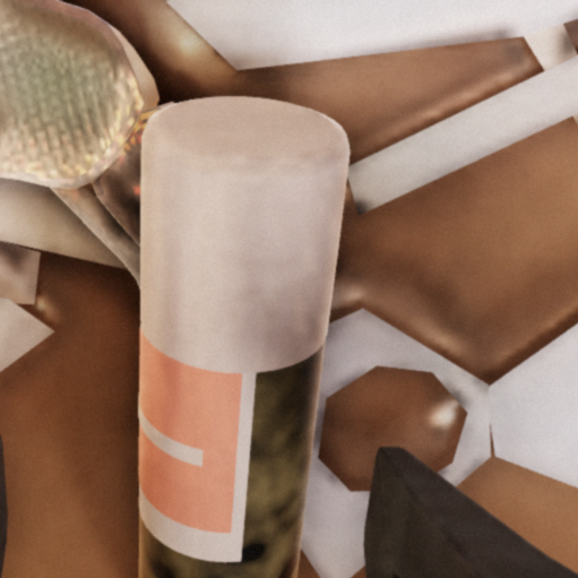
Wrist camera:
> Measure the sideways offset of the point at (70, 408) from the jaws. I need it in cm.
Left 1.5 centimeters
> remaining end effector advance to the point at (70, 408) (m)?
0.013 meters
